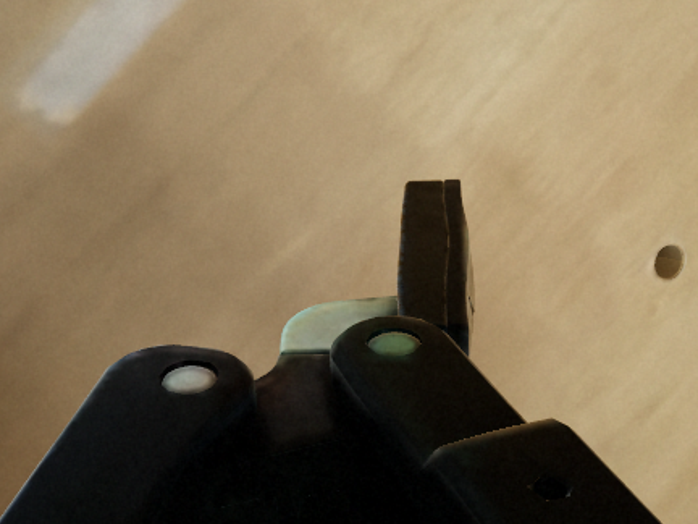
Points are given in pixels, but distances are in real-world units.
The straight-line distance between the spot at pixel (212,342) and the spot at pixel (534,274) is 8.4 cm.
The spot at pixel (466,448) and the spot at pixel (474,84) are 21.3 cm apart.
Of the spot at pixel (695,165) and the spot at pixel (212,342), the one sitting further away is the spot at pixel (695,165).
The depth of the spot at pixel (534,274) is 32.0 cm.
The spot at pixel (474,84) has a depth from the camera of 30.2 cm.
